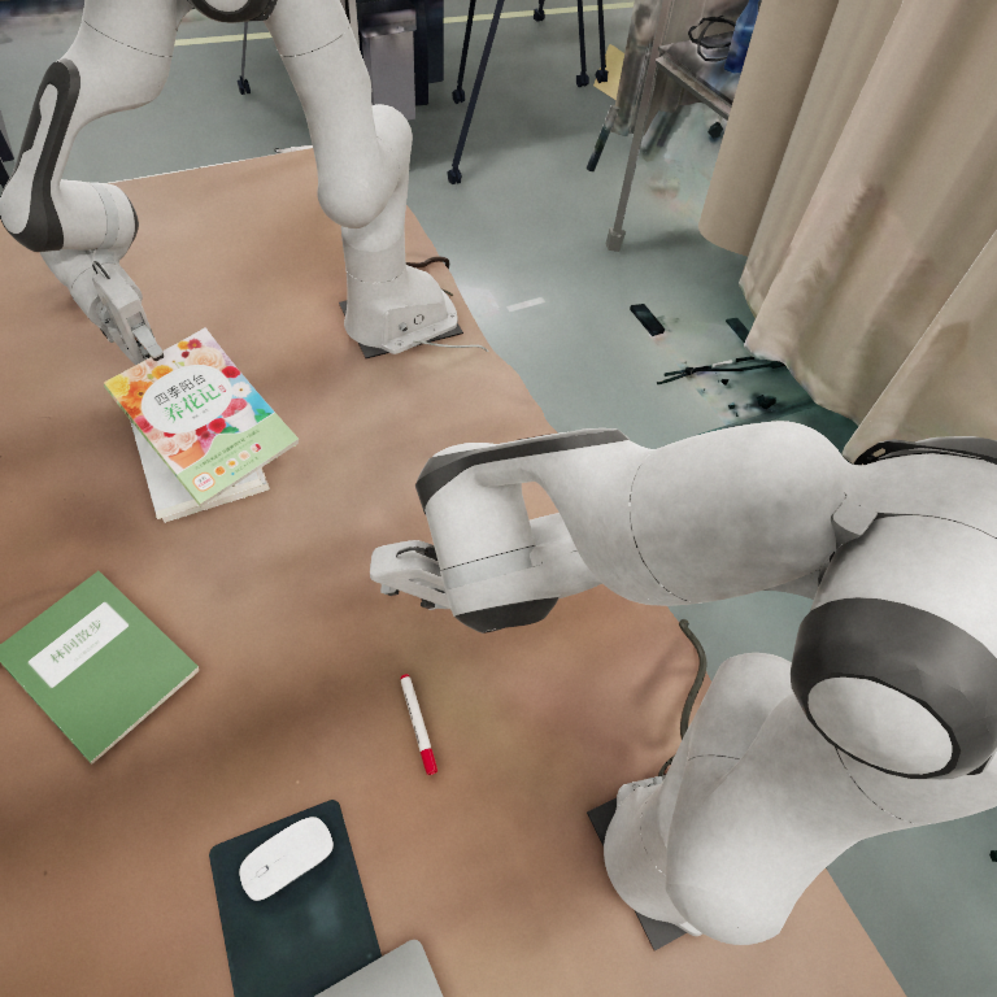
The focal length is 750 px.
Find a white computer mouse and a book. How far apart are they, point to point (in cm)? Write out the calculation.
White computer mouse: pixel (268, 866), depth ≈ 90.0 cm
Book: pixel (78, 649), depth ≈ 105.7 cm
Gap across the image ≈ 39.0 cm
Depth gap = 105.7 - 90.0 = 15.7 cm
Straight-line distance = √(gap across the image² + depth gap²) = √(39.0² + 15.7²) = 42.0 cm
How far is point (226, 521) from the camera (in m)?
1.209
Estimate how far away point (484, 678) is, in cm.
108.2
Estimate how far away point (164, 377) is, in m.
1.140
